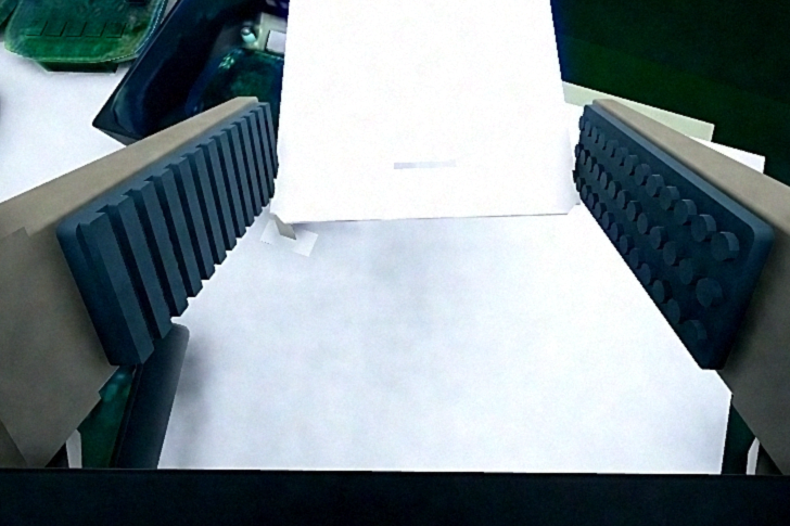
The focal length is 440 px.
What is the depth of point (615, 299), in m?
0.188
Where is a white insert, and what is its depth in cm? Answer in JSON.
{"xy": [498, 105], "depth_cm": 10.2}
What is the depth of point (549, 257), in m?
0.196
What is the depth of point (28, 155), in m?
0.222
